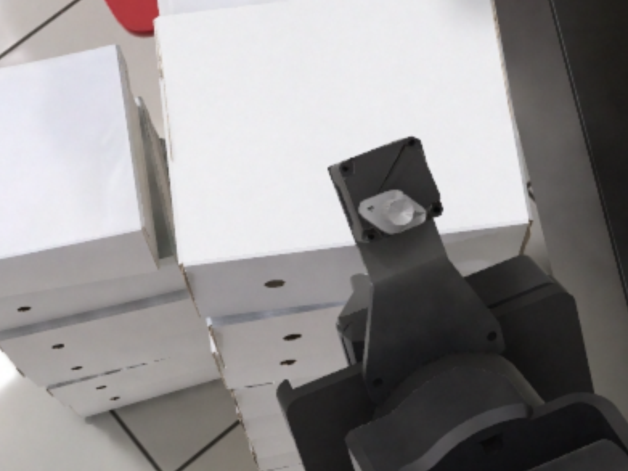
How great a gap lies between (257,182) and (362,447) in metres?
0.17

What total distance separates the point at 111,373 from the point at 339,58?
516 millimetres

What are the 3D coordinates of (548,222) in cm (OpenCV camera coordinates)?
(19.4, -1.1, 112.8)

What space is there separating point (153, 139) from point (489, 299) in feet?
1.50

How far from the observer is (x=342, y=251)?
545mm

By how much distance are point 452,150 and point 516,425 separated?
178 millimetres

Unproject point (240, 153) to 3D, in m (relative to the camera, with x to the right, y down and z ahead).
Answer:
(-0.030, -0.033, 0.551)

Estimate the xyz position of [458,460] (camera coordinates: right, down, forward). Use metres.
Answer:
(0.042, 0.066, 0.395)

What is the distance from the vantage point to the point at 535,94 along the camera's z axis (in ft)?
3.58

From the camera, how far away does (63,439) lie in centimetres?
114.7

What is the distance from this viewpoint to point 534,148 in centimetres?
113.3

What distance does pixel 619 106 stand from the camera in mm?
967

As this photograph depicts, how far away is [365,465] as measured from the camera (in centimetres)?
40.2

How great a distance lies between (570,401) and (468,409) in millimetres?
30

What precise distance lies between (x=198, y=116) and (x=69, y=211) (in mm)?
229

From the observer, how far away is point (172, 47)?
565 mm

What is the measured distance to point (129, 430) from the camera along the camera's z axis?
1.15 m

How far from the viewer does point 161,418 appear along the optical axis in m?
1.15
